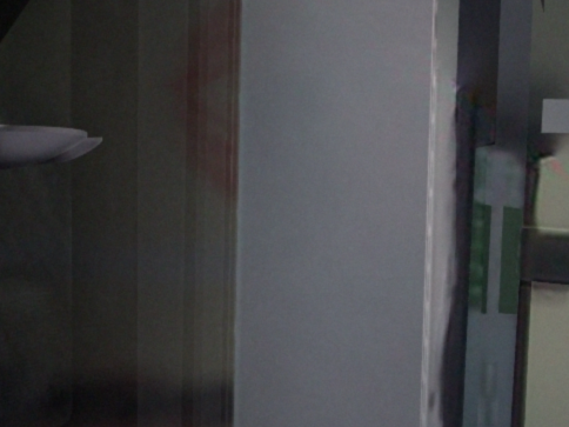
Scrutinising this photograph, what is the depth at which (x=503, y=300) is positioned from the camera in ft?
3.170

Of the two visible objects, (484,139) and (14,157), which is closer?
(14,157)

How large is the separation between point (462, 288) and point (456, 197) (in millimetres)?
105

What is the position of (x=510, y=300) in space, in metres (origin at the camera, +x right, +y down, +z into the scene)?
(0.259, 0.099, 0.964)

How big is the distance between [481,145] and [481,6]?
0.155m

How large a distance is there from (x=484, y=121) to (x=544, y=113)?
0.220 feet

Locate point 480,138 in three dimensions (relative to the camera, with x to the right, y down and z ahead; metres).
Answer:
(0.222, -0.085, 0.954)

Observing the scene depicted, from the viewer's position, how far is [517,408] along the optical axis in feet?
3.202

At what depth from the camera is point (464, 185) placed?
96.1cm

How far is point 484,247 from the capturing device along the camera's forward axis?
968 mm

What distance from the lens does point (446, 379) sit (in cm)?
98.1

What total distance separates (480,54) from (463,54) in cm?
1.8

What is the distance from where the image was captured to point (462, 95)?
0.954 m

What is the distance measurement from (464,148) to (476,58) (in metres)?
0.103

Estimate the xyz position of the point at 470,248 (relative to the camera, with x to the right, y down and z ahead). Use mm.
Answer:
(213, 40, 964)

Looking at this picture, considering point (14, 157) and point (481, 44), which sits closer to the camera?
point (14, 157)

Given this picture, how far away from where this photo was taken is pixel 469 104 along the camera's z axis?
95.3 centimetres

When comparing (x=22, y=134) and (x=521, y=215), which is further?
(x=521, y=215)

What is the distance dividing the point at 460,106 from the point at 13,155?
844 millimetres

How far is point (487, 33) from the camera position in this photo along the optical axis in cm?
94.2

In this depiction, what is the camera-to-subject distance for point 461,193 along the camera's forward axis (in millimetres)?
963
